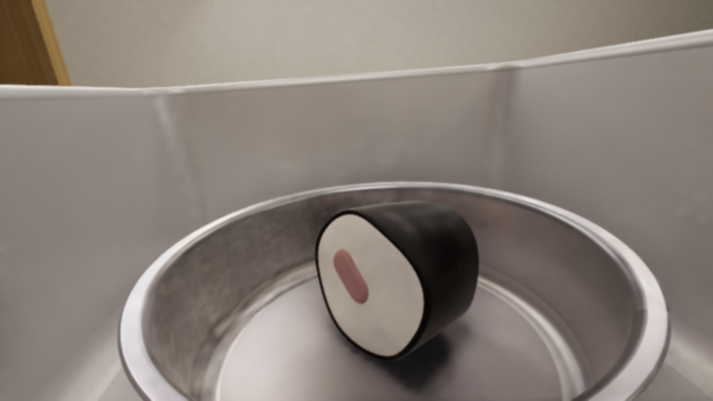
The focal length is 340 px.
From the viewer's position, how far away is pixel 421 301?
2.48 inches

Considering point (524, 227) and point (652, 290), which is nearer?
point (652, 290)

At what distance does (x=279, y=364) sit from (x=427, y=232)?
0.155 feet

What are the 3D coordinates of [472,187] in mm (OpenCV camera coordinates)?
(37, -4, 108)

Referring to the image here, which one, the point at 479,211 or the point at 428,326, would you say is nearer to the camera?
the point at 428,326

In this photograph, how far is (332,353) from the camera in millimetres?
82

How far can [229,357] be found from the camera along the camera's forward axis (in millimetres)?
83

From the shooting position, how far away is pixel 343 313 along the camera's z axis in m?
0.08

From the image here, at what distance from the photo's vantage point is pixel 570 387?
0.07m

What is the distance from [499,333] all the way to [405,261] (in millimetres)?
40

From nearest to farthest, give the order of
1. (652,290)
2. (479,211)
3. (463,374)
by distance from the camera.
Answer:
(652,290), (463,374), (479,211)

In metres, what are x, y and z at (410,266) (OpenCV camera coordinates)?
(0.010, 0.013, 0.063)

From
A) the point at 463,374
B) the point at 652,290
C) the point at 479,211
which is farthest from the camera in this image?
the point at 479,211

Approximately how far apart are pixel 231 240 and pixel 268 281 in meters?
0.02

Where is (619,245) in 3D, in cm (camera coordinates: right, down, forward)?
(5.1, 0.9, 6.5)

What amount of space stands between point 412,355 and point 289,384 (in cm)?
2.9

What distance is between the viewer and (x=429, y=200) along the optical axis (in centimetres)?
11.5

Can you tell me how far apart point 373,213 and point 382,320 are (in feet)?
0.07

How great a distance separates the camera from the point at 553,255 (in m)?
0.08

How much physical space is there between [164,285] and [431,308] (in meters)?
0.05

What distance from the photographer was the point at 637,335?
0.142ft

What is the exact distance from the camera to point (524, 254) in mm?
94
